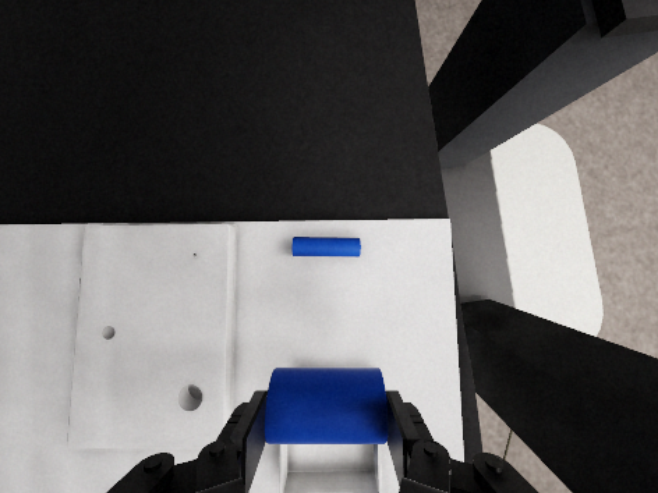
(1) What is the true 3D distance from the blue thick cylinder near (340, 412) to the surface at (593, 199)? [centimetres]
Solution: Around 136.1 cm.
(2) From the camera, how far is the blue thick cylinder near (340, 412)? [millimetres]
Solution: Looks like 137 mm.
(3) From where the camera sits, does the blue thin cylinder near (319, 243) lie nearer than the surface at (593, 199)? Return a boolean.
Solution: True
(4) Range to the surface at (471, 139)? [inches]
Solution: Close to 19.3 in.
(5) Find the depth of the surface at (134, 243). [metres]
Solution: Approximately 0.197 m.
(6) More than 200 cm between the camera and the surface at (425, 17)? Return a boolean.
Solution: False
